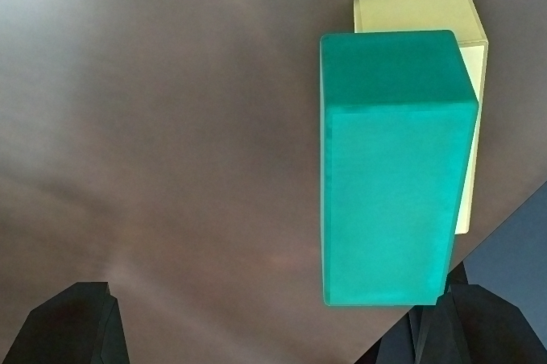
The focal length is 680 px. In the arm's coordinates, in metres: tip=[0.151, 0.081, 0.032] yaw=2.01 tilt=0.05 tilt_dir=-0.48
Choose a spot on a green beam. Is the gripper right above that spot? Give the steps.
Green beam: at (410, 96)
Where the gripper would land: (280, 43)
Gap right in the image ≈ 0.025 m
Gap up in the image ≈ 0.020 m (as if seen from straight overhead; perspective puts the point's pixel below the landing spot)
Image right, in the arm's axes = (cos(yaw), sin(yaw)) = (cos(2.01), sin(2.01)) = (-0.425, 0.905)
Image up, in the arm's axes = (-sin(yaw), cos(yaw)) = (-0.905, -0.425)
Move = gap right × image right + gap up × image up = 0.025 × (-0.425, 0.905) + 0.020 × (-0.905, -0.425) = (-0.029, 0.014) m
New position = tip + move = (0.151, 0.081) + (-0.029, 0.014) = (0.122, 0.095) m
Length of the move = √((-0.029)² + 0.014²) = 0.032 m
Lined up (within 0.02 m)? 0.032 ≥ 0.02, so no
